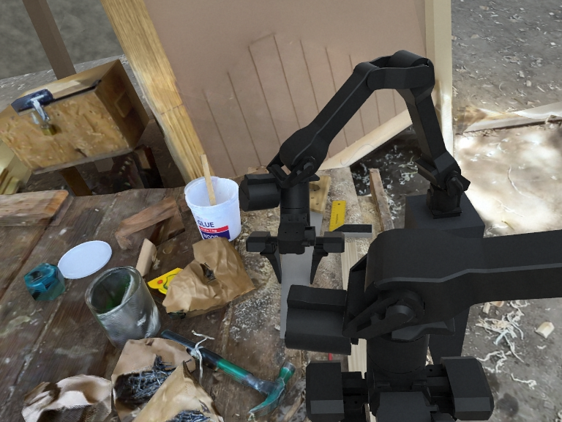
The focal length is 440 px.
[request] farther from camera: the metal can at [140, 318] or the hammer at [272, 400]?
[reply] metal can
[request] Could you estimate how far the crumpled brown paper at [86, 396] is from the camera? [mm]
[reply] 704
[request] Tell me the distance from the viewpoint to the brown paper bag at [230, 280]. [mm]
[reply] 895
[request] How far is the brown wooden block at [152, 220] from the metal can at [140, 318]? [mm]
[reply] 311
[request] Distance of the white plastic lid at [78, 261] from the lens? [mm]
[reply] 1049
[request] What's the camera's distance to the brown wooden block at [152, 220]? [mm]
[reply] 1049
